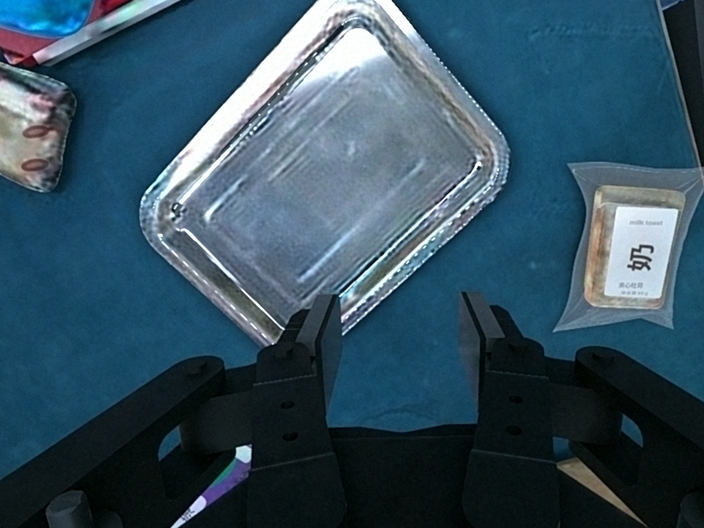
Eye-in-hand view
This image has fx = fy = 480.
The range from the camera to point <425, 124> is 36.9 cm.
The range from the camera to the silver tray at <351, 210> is 39.3 cm.
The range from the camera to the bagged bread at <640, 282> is 34.6 cm.
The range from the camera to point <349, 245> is 40.2 cm.
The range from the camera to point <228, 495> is 7.7 cm.
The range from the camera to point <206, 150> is 37.8 cm.
